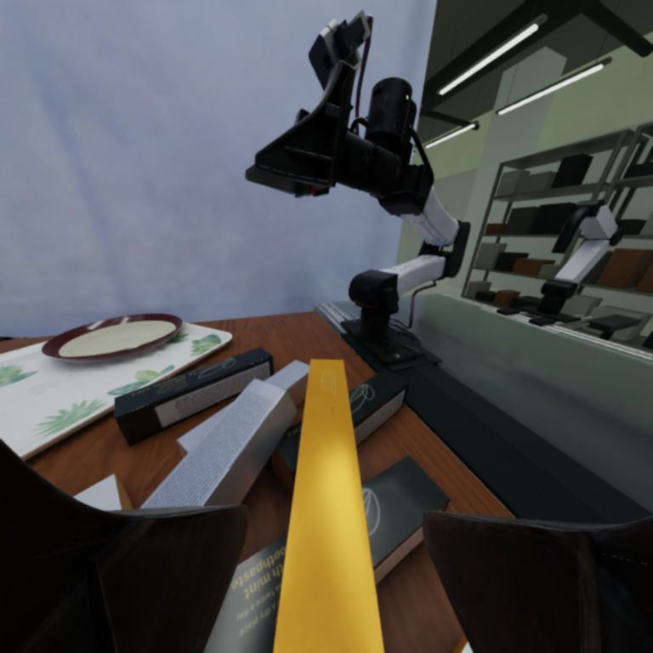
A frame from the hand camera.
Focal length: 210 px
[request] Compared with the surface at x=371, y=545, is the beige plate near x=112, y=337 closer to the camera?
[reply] no
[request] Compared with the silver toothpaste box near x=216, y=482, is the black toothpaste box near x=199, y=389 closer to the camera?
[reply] no
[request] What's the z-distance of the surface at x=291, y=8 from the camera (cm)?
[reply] 43.5 cm
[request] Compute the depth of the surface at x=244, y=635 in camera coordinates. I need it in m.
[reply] 0.098 m
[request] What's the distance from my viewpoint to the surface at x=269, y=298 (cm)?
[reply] 65.1 cm
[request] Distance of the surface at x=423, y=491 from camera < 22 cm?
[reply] yes
